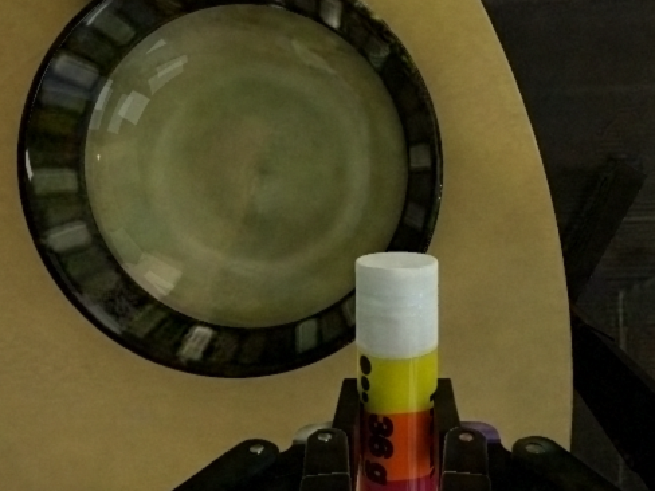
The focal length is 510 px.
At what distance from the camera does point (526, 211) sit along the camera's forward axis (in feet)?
0.917

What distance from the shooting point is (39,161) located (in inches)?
10.34

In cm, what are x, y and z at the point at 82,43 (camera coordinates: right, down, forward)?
(-11.3, -9.6, 24.9)

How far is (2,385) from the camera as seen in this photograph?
354mm

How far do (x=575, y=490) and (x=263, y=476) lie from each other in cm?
7.9

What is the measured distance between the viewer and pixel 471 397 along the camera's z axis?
0.306 meters

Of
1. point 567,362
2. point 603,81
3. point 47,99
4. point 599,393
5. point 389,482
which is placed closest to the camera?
point 389,482

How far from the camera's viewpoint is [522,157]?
0.274 m

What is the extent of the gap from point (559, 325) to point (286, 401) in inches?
6.71

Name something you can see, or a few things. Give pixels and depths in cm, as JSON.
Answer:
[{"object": "bowl", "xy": [236, 169], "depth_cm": 29.8}]

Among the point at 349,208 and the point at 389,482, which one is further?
the point at 349,208

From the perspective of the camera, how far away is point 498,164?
0.277m

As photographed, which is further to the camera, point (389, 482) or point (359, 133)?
point (359, 133)

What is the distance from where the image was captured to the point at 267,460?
14.5cm

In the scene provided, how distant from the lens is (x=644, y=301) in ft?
3.156

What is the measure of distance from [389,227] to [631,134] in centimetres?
88.2

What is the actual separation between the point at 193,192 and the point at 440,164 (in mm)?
149

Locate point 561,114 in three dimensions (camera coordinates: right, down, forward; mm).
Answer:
(462, -257, 924)
